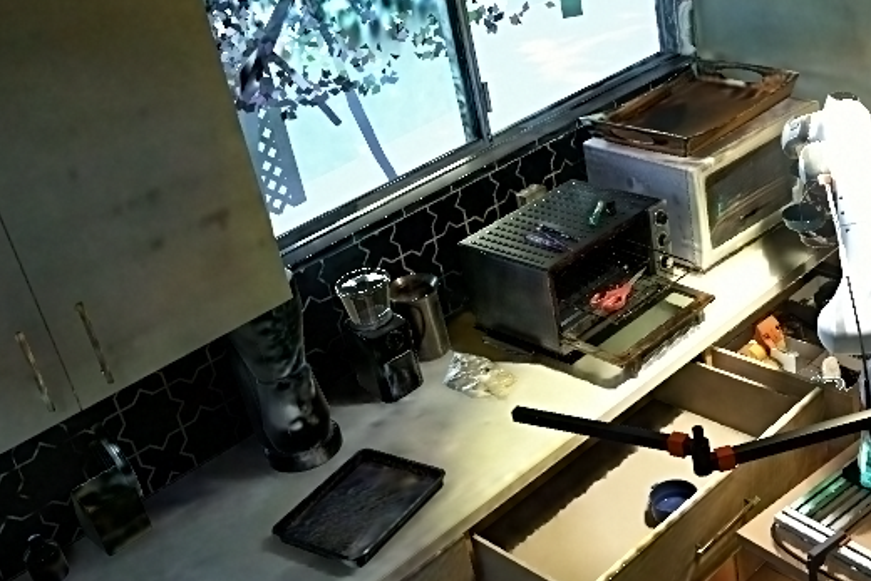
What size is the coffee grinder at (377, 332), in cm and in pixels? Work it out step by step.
Physical span ~ 31.3 cm
Edge pixels: (361, 269), (396, 401)
Span in the image = sqrt((396 - 361)**2 + (401 - 269)**2) = 137 px
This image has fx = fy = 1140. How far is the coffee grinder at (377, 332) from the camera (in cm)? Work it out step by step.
Depth = focal length * physical span / span in the image = 1140 * 31.3 / 137 = 260.5 cm
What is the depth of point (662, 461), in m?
2.655
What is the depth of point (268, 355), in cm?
230.6
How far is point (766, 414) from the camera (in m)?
2.619
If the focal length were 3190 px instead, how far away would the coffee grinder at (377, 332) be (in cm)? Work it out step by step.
Depth = focal length * physical span / span in the image = 3190 * 31.3 / 137 = 728.8 cm
